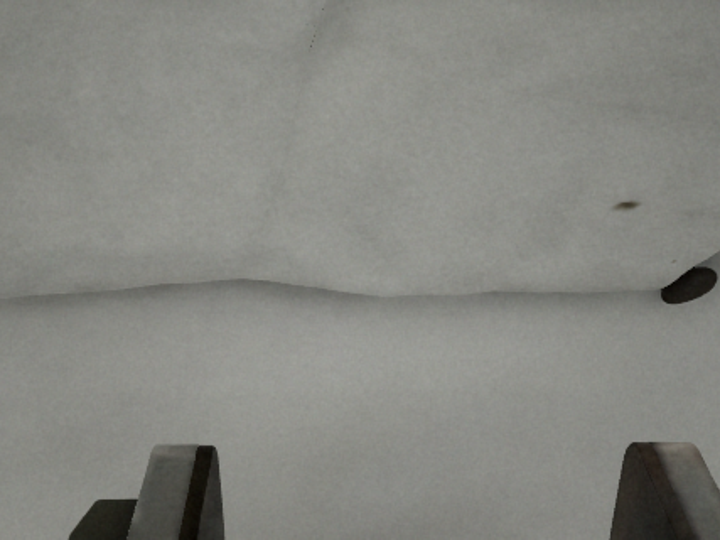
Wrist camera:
Query: Which is nearer to us in this shot, the surface at (x=454, y=76) or the surface at (x=279, y=532)?
Result: It's the surface at (x=454, y=76).
Query: Depth reading at the surface at (x=515, y=510)?
Result: Approximately 23.1 cm.
Query: How far is the surface at (x=381, y=390) from where the picture was taken?
Result: The camera is 21.4 cm from the surface at (x=381, y=390).
Query: Is the separation between the surface at (x=715, y=172) and the camera under 24 cm? Yes or no?
Result: Yes.
